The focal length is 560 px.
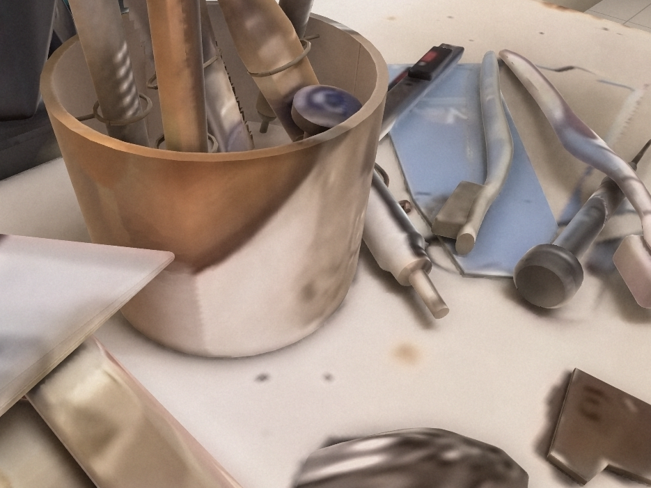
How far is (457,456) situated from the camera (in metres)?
0.124

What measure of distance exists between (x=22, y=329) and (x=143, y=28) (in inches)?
3.22

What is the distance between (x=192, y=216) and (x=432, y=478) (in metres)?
0.077

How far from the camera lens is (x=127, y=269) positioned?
9.6cm

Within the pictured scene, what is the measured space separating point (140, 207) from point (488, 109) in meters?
0.180

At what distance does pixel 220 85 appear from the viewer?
153 millimetres

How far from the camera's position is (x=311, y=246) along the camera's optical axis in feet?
0.460

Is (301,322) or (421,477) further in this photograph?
(301,322)

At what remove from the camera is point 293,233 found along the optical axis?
13.3 cm

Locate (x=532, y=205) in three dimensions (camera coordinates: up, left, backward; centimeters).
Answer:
(1.5, -7.9, -21.9)

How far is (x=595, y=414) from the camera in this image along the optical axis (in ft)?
0.502

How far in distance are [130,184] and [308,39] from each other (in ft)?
0.251

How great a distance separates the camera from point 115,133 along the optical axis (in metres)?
0.133

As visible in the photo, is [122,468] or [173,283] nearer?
[122,468]

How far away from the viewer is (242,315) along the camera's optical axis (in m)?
0.147

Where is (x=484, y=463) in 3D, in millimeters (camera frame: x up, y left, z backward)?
(-47, -34, -122)

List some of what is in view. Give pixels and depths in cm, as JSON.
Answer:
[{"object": "brown metal plate", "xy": [585, 438], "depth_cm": 14.8}]

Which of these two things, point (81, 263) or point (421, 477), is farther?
point (421, 477)
